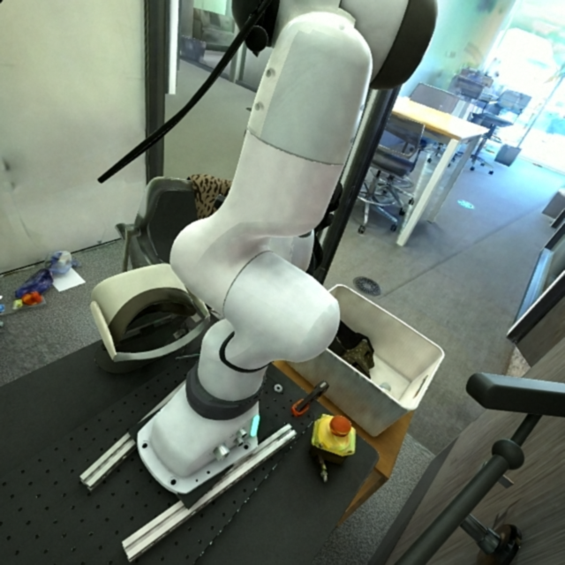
Need depth of the blue bag @ (37,279) from the camera. (in millimeters)
Answer: 1888 mm
Which is at less depth: the headset @ (127,301) or the spot at (146,162)?
Answer: the headset @ (127,301)
Where along the depth axis is the emergency stop button @ (332,436), counting from the camera? (in millimeters)
Answer: 668 mm
Camera distance of the silver aluminium profiles @ (160,526)? (in millimeters)
Answer: 537 mm
Between the spot at (32,53) and the spot at (267,411), which is at greater depth?
Answer: the spot at (32,53)
What's the camera's distance to the spot at (51,552)? (in millimeters)
Answer: 499 mm
depth from camera for the spot at (104,8)
(in millimeters)
Answer: 1656 mm
What distance separates the spot at (300,119) from the camera? (in millimeters)
Answer: 312 mm
